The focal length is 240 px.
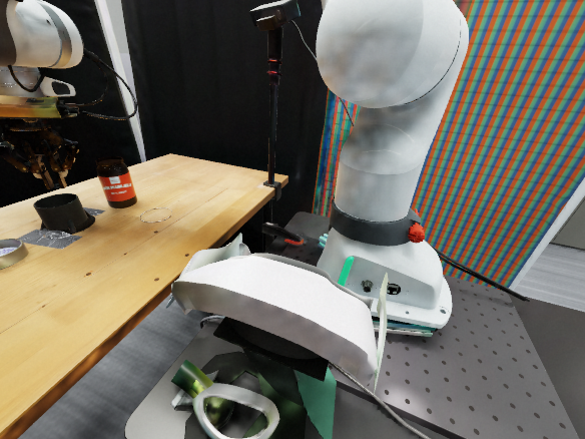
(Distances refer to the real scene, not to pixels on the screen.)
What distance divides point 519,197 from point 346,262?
1025 mm

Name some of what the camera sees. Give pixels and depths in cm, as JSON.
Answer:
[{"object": "white loop handle", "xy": [204, 400], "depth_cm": 28.1}, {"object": "hollow ring", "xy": [11, 243], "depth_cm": 49.2}, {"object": "white headset", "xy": [293, 310], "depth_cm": 16.1}, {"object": "black holder", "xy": [56, 230], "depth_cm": 54.8}, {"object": "dark jar", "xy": [118, 194], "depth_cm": 64.3}]

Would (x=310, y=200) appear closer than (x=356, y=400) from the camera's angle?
No

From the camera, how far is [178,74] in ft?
3.278

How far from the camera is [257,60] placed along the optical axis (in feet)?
3.002

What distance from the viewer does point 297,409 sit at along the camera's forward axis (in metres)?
0.298

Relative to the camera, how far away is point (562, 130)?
0.836 meters

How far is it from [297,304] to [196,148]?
44.12 inches

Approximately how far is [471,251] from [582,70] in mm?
703

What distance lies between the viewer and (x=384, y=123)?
0.322 m

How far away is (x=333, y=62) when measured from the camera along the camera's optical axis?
0.686 ft

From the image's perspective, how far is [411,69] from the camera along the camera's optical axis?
197 mm

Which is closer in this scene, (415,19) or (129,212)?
(415,19)

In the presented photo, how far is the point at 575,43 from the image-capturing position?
0.740 m

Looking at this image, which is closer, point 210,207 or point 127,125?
point 210,207

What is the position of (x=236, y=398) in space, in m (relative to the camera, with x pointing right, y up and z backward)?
(-0.063, -0.200, -0.268)

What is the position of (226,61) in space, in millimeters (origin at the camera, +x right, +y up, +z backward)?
(-255, 609, -932)

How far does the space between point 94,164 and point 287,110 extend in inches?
35.43
